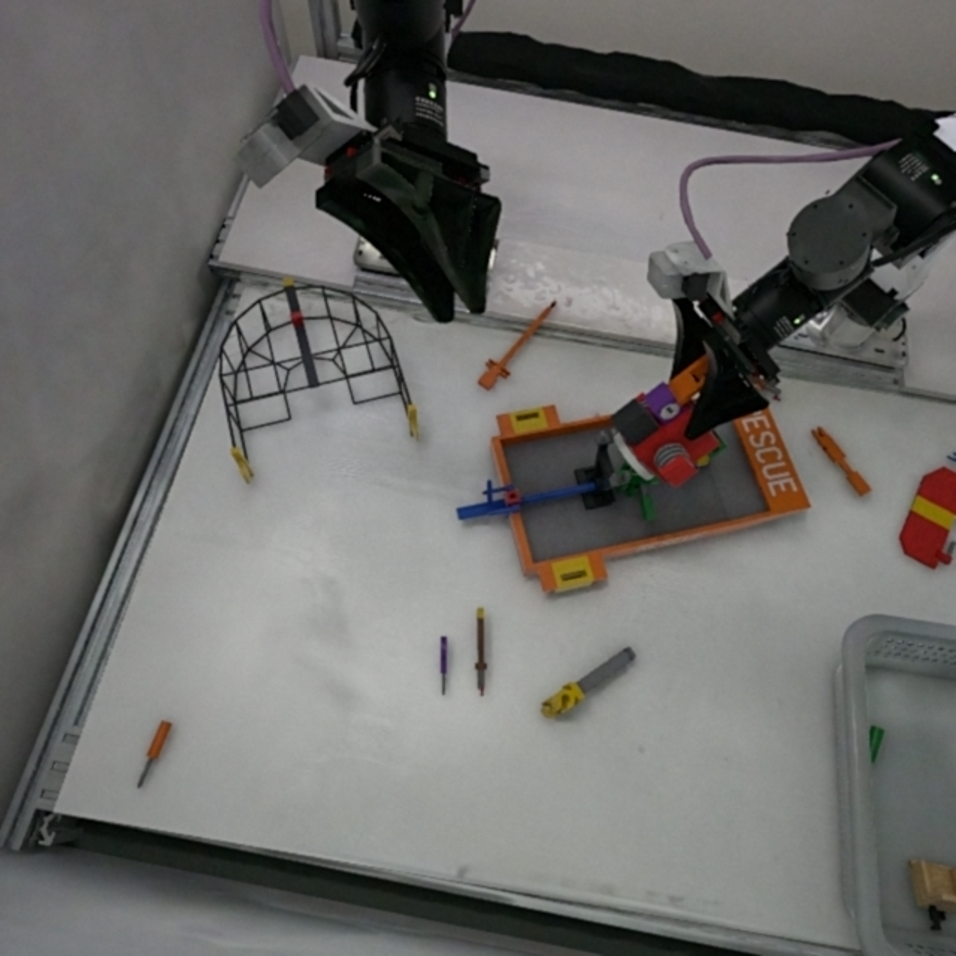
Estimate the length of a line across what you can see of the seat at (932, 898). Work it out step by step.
Real size ≈ 7.0 cm
Edge pixels: (932, 863), (932, 930)
Size in the image = 930 - 863 = 67 px
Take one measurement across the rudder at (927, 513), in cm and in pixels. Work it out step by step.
Real size ≈ 13.2 cm
Edge pixels: (927, 473), (927, 566)
Size in the image = 566 - 473 = 93 px
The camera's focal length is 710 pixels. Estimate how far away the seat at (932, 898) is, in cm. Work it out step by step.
Depth = focal length * real size / size in the image = 710 * 7.0 / 67 = 74.2 cm
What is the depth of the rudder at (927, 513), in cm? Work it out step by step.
Depth = focal length * real size / size in the image = 710 * 13.2 / 93 = 100.8 cm
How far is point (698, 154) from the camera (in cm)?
119.0
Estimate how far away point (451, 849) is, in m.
0.780
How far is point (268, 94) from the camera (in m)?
1.184
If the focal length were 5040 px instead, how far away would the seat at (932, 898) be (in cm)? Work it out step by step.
Depth = focal length * real size / size in the image = 5040 * 7.0 / 67 = 526.6 cm
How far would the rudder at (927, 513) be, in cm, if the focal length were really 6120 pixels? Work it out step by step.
Depth = focal length * real size / size in the image = 6120 * 13.2 / 93 = 868.6 cm
